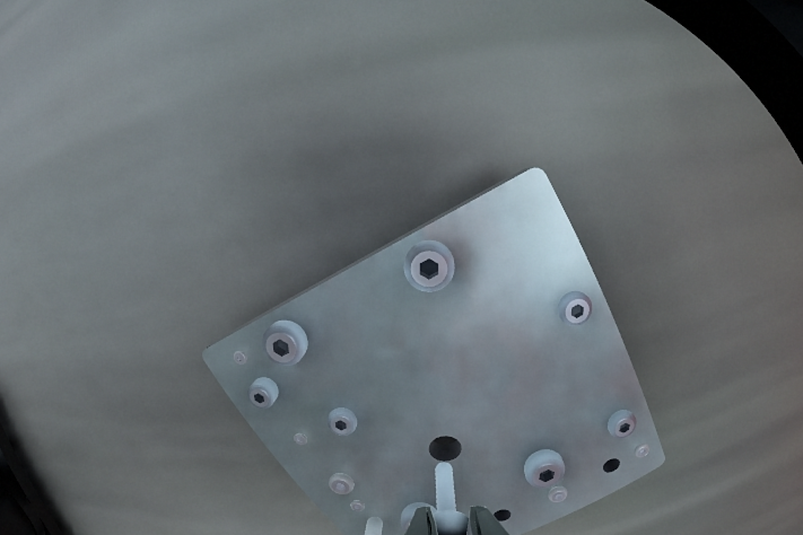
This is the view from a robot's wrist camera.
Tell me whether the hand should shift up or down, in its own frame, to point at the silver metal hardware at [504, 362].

Up

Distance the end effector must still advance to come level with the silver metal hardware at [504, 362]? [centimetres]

3.2 cm

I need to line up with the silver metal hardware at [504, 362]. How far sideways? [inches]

Right: 0.7 in

